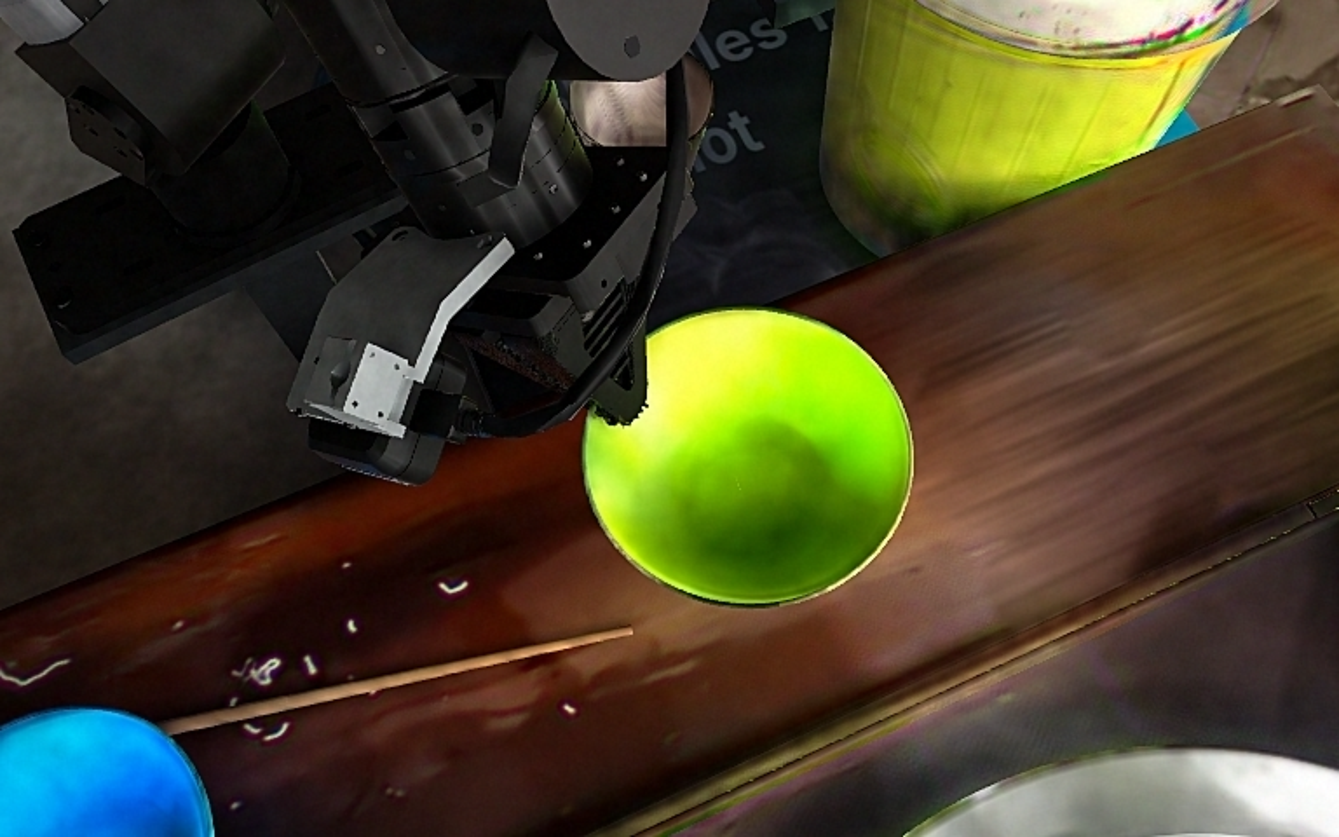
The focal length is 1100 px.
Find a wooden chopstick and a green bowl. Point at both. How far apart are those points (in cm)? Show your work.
Wooden chopstick: pixel (403, 677), depth ≈ 47.5 cm
Green bowl: pixel (757, 471), depth ≈ 44.6 cm
Difference across the image ≈ 17.6 cm
Depth difference = 47.5 - 44.6 = 2.9 cm
Total distance = √(difference across the image² + depth difference²) = √(17.6² + 2.9²) = 17.8 cm
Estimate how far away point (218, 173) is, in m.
0.491
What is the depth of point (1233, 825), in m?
0.419
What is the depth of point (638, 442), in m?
0.432
